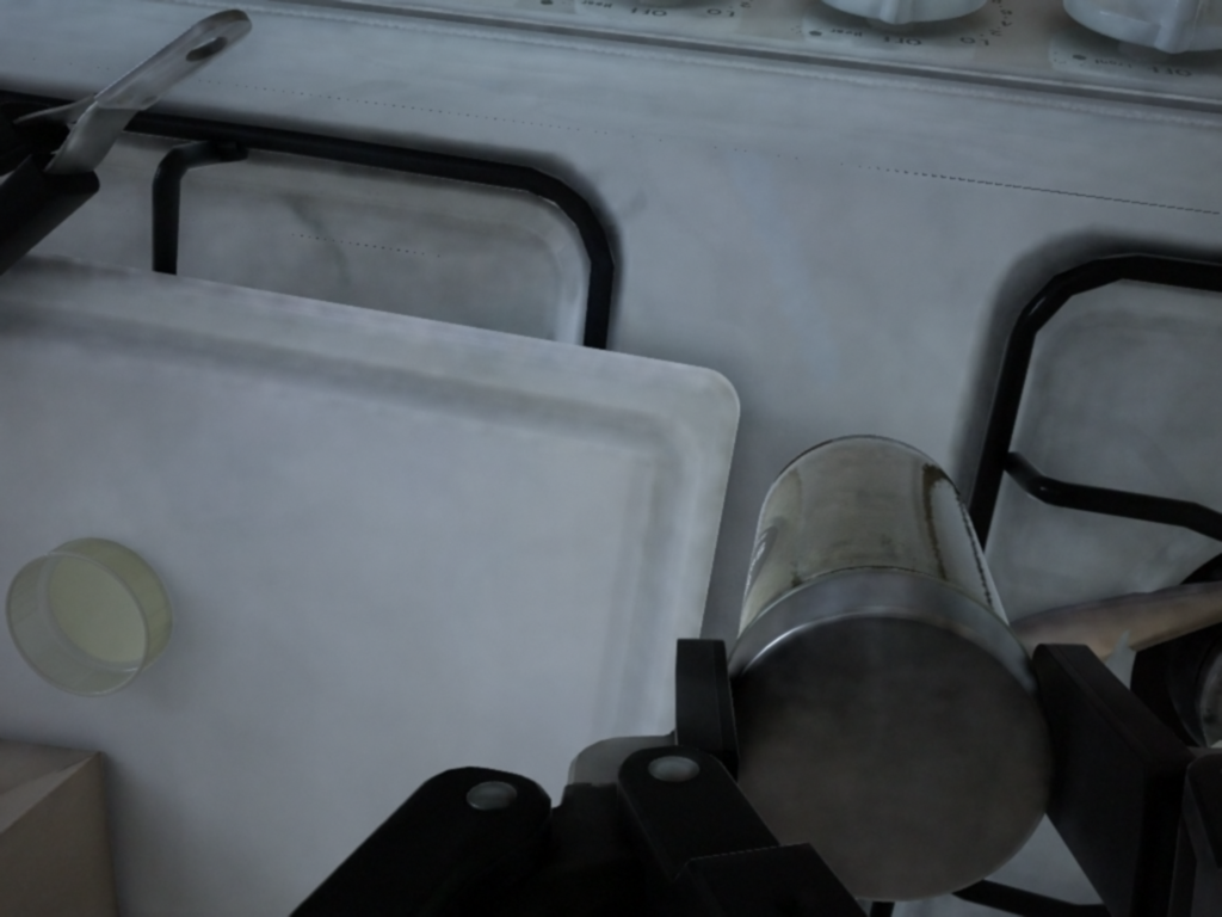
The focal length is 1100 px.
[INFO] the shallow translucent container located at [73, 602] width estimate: 44 millimeters.
